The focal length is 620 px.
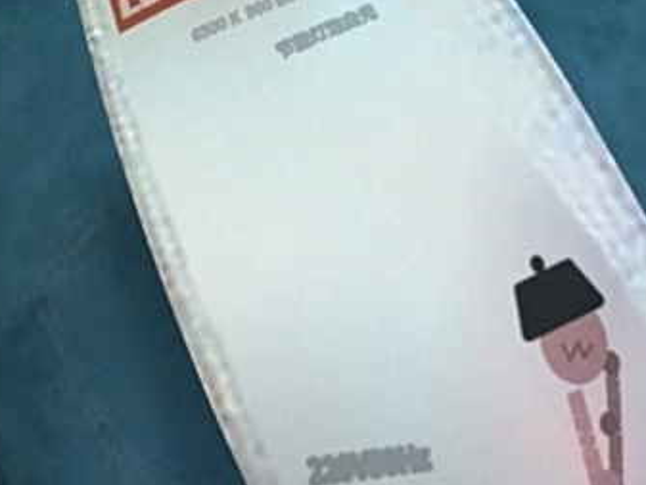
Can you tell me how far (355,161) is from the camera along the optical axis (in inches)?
5.33

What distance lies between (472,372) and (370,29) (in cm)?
8.3

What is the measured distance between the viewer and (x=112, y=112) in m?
0.15

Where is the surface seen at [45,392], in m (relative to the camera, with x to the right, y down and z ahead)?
(-0.111, 0.057, 0.226)

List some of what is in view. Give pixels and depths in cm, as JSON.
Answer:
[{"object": "white box", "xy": [447, 334], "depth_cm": 12.4}]

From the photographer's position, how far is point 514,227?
0.13 m

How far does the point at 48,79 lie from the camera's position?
262mm

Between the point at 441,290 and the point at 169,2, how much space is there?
0.10m

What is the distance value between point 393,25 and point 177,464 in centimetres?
16.5

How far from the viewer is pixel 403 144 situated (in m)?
0.14

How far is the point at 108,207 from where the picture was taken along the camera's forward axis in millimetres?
241

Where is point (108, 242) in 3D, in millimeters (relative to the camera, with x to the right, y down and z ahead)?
(-85, -1, 238)

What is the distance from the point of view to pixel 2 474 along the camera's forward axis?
0.722 ft

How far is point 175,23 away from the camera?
151 millimetres
